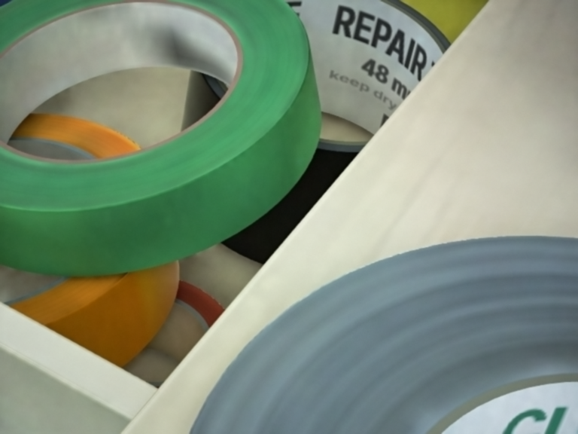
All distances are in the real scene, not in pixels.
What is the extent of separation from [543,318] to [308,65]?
229mm

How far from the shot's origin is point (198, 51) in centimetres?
54.7

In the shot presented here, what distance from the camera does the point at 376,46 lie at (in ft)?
1.998

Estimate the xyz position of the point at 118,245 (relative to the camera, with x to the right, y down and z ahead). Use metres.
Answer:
(-0.045, 0.007, 0.481)

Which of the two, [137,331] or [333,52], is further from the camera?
[333,52]

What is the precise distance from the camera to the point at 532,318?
11.32 inches

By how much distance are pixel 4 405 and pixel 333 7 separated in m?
0.219

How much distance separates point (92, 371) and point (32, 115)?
0.149 m

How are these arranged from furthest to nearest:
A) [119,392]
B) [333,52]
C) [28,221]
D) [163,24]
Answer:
[333,52]
[163,24]
[28,221]
[119,392]

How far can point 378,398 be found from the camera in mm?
270

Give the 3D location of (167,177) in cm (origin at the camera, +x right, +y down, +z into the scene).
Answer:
(-3.2, -1.0, 47.7)

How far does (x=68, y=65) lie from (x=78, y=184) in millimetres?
82

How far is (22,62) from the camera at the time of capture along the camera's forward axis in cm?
54.1

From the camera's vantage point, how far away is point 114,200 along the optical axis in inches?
18.63

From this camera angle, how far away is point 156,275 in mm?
503

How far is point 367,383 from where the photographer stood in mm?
272

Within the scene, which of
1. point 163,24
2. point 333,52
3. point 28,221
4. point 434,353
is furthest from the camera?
point 333,52

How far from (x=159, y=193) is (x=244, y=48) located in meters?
0.064

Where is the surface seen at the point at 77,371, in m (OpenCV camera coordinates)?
(-0.049, 0.036, 0.423)

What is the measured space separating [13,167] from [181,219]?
0.162 feet

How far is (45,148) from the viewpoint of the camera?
0.543 m

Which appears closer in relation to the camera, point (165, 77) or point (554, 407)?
point (554, 407)

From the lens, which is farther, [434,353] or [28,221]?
[28,221]
